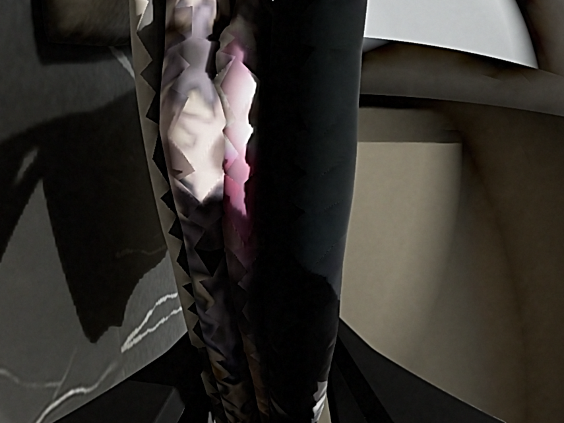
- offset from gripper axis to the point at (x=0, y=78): 11.9 centimetres left, 9.5 centimetres up.
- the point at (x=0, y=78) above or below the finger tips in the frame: Above.
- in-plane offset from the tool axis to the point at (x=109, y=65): 12.3 centimetres left, 10.0 centimetres up.
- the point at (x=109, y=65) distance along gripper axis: 14.6 centimetres.
